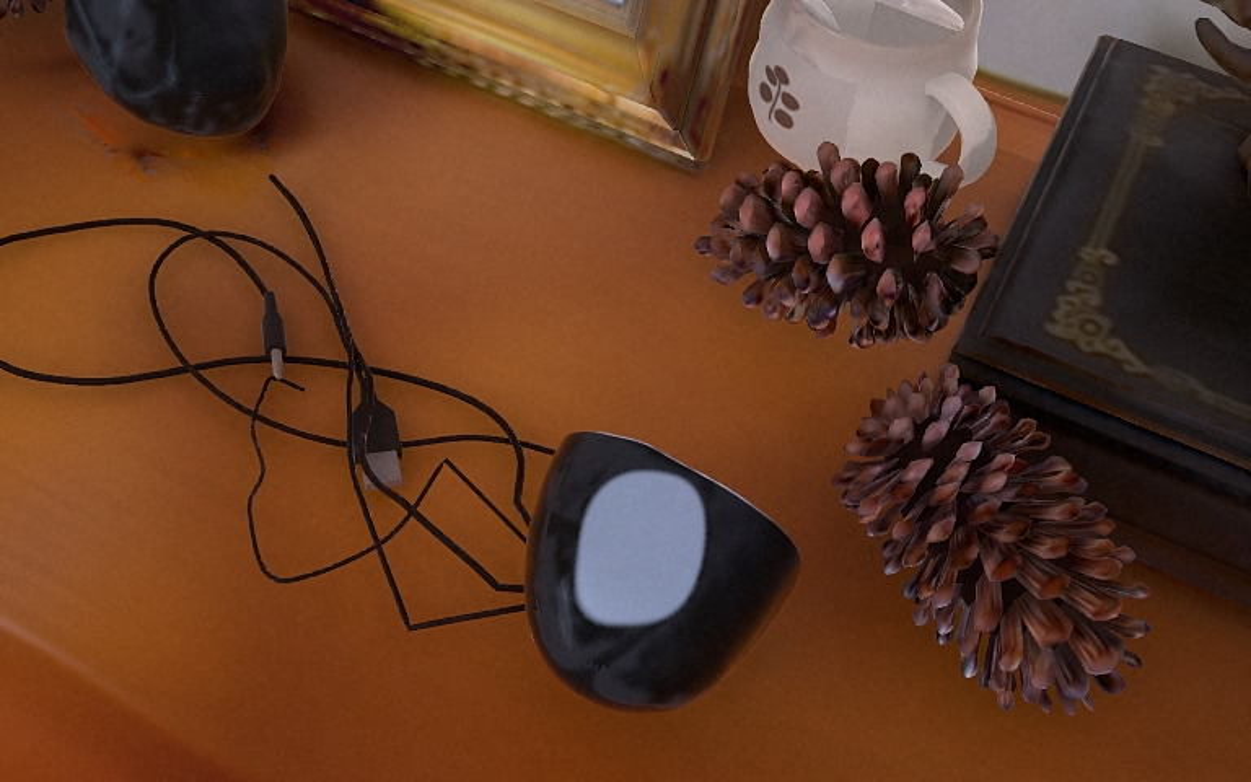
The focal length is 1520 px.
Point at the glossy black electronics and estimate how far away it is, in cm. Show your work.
Pixel: (613, 510)
Edge pixels: (529, 524), (754, 646)
Size in pixels = sqrt((754 - 529)^2 + (646 - 524)^2) = 256 px
Physical size ≈ 7.2 cm
Depth = focal length * physical size / size in pixels = 1520 * 7.2 / 256 = 42.8 cm
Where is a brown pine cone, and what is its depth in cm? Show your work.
Pixel: (1054, 595)
Edge pixels: (886, 393), (1099, 689)
Size in pixels = sqrt((1099 - 886)^2 + (689 - 393)^2) = 365 px
Physical size ≈ 10.5 cm
Depth = focal length * physical size / size in pixels = 1520 * 10.5 / 365 = 43.7 cm
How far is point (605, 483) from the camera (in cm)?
41.9
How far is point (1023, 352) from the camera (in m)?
0.48
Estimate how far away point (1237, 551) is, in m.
0.49
